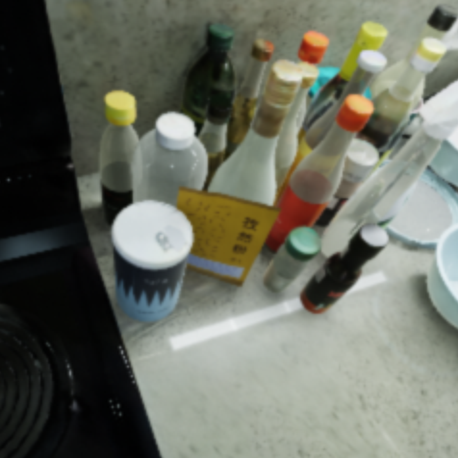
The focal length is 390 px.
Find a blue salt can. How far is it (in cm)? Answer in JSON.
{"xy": [139, 276], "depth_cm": 41.0}
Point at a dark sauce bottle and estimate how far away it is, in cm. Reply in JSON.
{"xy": [335, 281], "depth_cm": 47.7}
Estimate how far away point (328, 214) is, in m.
0.600
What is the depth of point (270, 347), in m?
0.516
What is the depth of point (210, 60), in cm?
47.5
